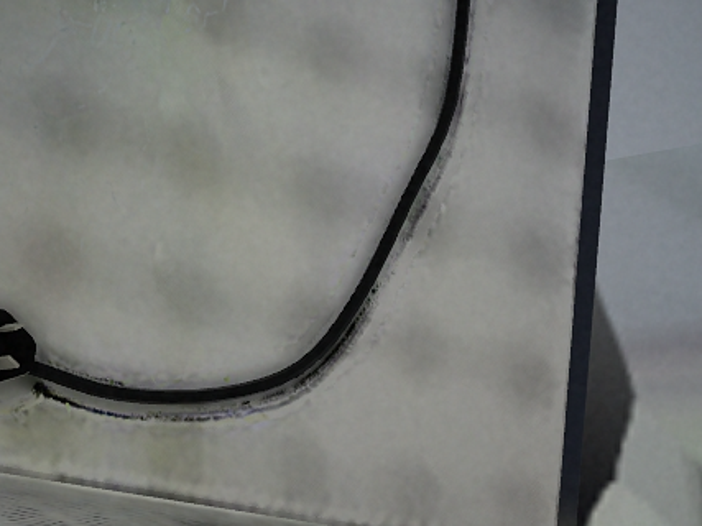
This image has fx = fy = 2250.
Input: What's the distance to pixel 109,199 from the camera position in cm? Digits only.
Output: 105.0
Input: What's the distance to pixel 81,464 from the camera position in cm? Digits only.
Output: 102.7
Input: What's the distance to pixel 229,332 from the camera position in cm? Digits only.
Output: 108.6
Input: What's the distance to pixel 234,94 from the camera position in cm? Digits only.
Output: 110.2
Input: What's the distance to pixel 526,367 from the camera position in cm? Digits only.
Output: 121.0
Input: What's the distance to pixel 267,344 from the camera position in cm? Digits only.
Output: 110.0
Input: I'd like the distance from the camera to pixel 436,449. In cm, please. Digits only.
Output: 116.4
